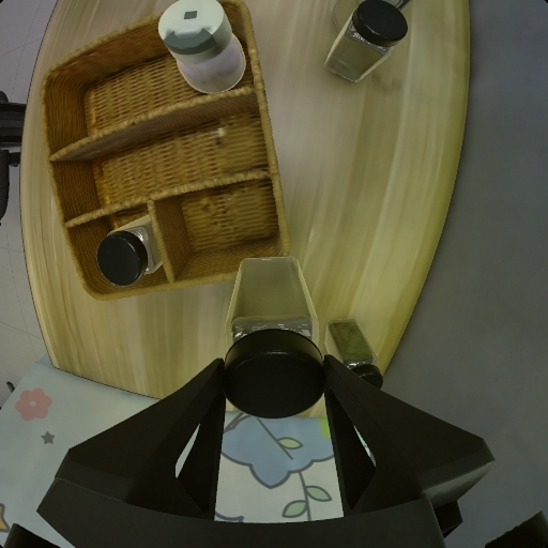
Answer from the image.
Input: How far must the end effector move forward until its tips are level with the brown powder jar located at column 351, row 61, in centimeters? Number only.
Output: 15.7
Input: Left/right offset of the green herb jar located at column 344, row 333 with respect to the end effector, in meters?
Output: right: 0.086
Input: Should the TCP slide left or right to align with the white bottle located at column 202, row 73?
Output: left
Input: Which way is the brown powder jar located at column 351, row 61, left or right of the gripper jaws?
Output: right
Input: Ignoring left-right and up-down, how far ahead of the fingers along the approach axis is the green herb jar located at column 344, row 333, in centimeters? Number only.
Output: 16.9
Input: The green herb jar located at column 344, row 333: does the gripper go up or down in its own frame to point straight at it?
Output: down
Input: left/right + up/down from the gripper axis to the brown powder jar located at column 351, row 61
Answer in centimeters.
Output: right: 7.4 and up: 19.2
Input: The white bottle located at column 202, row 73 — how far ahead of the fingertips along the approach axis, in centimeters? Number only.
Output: 12.9
